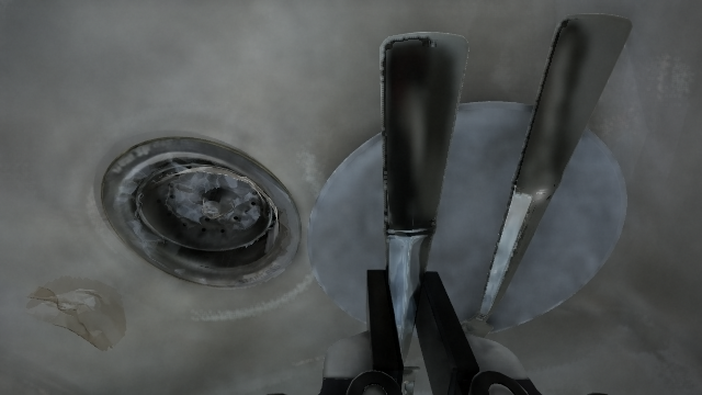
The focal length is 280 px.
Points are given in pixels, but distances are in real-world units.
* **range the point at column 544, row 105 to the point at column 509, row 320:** 12.2 centimetres
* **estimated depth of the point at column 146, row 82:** 12.6 centimetres
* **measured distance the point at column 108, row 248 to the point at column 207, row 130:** 11.3 centimetres
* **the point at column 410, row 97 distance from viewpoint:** 6.5 centimetres
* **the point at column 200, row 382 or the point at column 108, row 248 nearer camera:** the point at column 108, row 248
